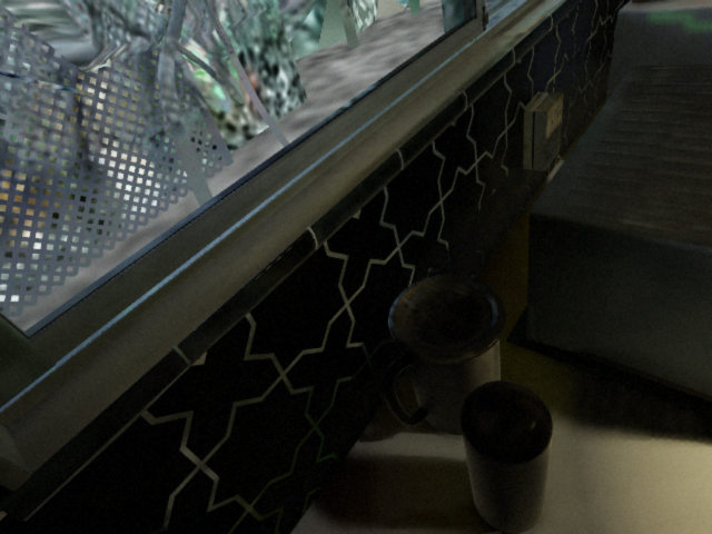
What distance separates the dark cylindrical container at pixel column 517, row 457 from the camera?
a) 113 millimetres
b) 599 millimetres
c) 197 millimetres
d) 343 millimetres
Answer: d
What distance separates the metal coffee container at pixel column 477, row 314 from the camera?
a) 2011 millimetres
b) 1241 millimetres
c) 765 millimetres
d) 472 millimetres
Answer: d
What distance separates the spot at column 260, row 225 from the camera?
a) 429 millimetres
b) 251 millimetres
c) 146 millimetres
Answer: a
What distance separates the spot at column 354, row 526 from the camera?
a) 506 millimetres
b) 97 millimetres
c) 168 millimetres
d) 291 millimetres
Answer: a
What distance separates the spot at column 686, row 329 from the camera?
a) 440 millimetres
b) 85 millimetres
c) 255 millimetres
d) 148 millimetres
Answer: a
What distance separates the spot at column 562, row 248 from the camera?
a) 471 millimetres
b) 109 millimetres
c) 980 millimetres
d) 226 millimetres
Answer: a
What is the distance between the camera and the spot at column 383, row 419?
a) 135 millimetres
b) 599 millimetres
c) 1264 millimetres
d) 284 millimetres
Answer: b
